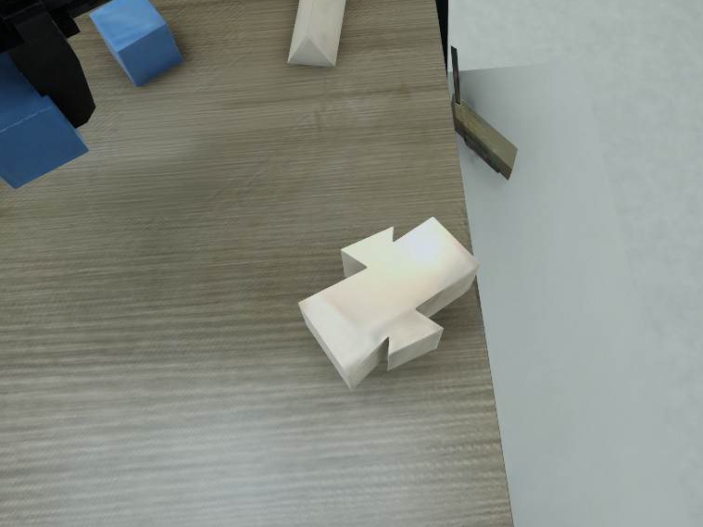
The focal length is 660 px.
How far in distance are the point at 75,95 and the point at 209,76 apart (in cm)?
14.5

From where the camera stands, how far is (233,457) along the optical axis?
0.953 feet

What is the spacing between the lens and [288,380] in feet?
0.989

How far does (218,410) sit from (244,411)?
0.012 meters

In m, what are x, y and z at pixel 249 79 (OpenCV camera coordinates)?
(-0.056, -0.100, 0.360)

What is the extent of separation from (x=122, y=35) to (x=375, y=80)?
0.132 meters

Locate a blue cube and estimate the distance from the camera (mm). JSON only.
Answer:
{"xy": [138, 31], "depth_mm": 336}

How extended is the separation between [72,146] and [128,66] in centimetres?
12.4

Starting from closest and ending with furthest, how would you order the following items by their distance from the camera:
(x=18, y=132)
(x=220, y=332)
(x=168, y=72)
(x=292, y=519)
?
(x=18, y=132), (x=292, y=519), (x=220, y=332), (x=168, y=72)

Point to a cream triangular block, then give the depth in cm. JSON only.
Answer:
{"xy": [321, 30], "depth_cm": 35.2}

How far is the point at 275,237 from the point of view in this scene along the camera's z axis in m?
0.327

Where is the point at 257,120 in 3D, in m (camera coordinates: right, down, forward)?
(-0.050, -0.076, 0.351)

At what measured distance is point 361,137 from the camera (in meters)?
0.344

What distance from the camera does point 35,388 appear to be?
30.5cm

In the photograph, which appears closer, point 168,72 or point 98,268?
point 98,268

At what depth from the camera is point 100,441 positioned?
0.295m

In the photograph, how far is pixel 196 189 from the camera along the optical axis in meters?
0.338

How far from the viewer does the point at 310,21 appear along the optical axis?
0.343m

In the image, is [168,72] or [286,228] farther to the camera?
[168,72]
